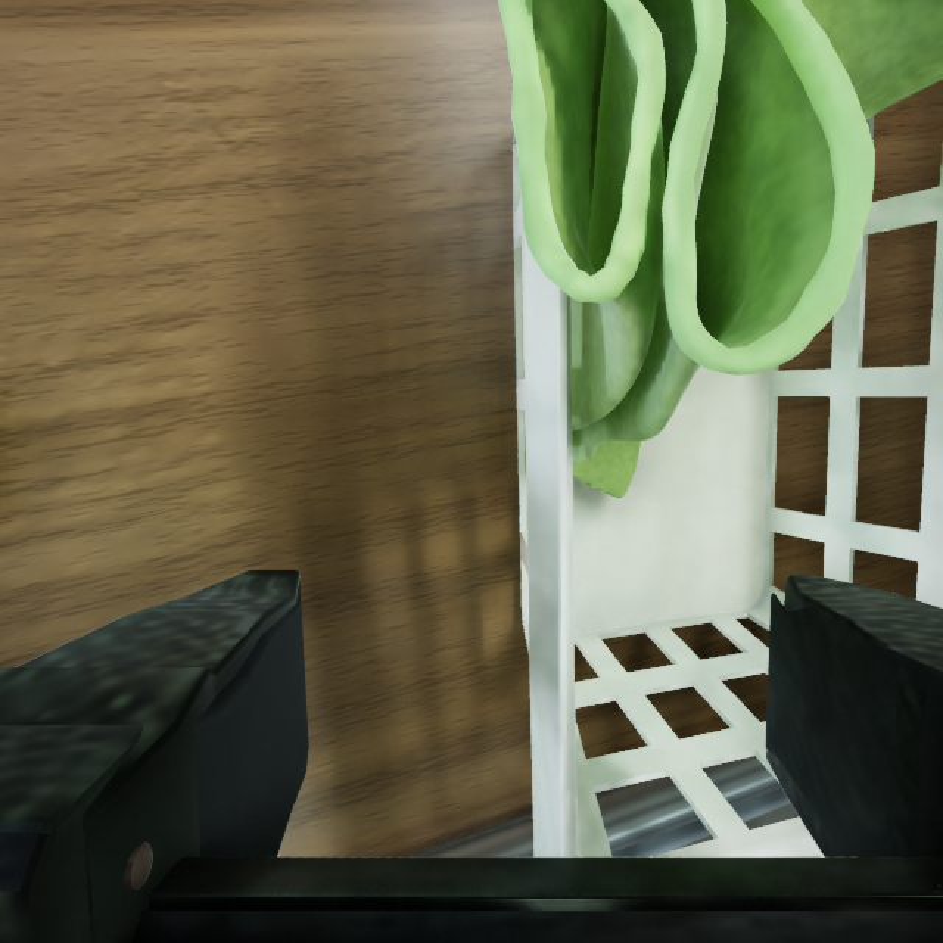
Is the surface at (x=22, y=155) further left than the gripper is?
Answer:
yes
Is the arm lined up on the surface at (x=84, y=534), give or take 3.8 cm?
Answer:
no
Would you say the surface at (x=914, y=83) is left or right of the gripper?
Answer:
Right, no doubt.
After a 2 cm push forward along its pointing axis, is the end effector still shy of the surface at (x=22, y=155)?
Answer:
yes
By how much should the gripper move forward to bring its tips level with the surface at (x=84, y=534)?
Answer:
3.6 cm in the pointing direction.
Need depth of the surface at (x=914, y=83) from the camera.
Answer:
Approximately 10.6 cm.
